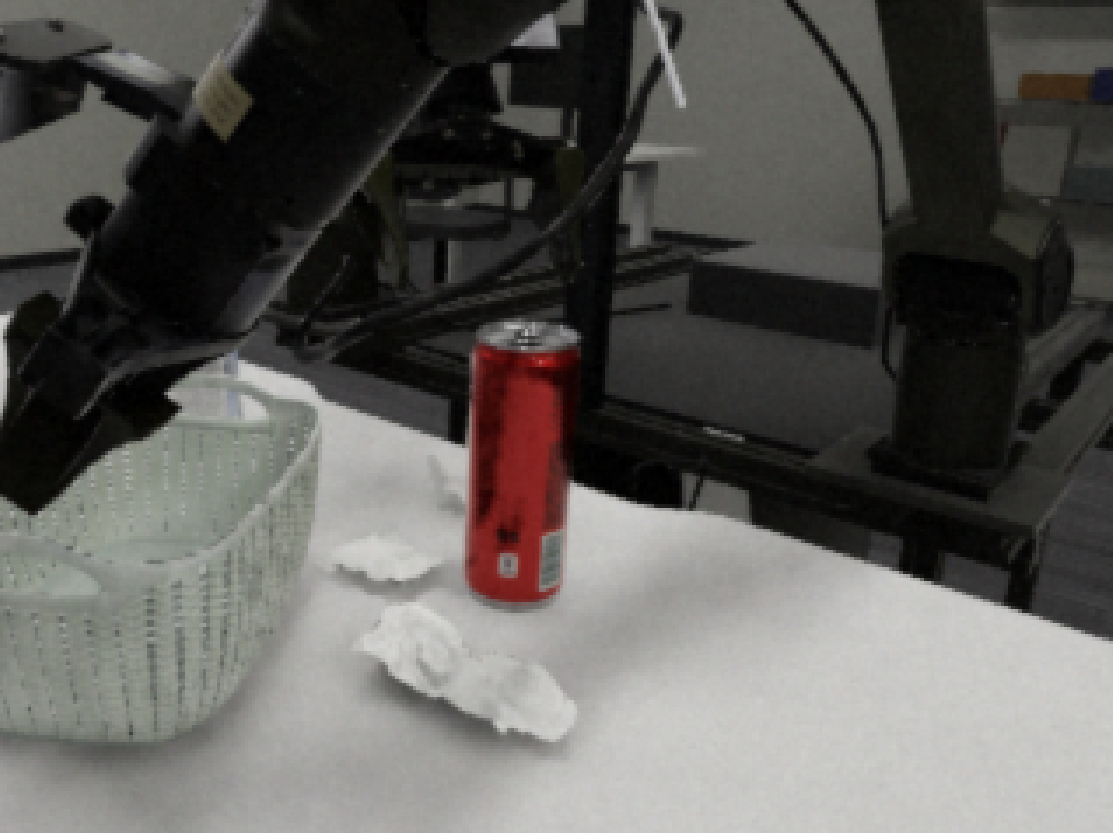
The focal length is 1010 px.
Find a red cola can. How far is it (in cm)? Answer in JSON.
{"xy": [537, 502], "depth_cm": 52.2}
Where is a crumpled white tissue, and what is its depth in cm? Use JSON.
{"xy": [495, 691], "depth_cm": 43.8}
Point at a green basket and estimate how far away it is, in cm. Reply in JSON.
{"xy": [106, 677], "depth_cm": 39.8}
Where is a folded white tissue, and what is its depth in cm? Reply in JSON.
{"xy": [369, 551], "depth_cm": 58.1}
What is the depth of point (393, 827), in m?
0.39
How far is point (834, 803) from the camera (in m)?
0.41
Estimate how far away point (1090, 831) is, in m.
0.40
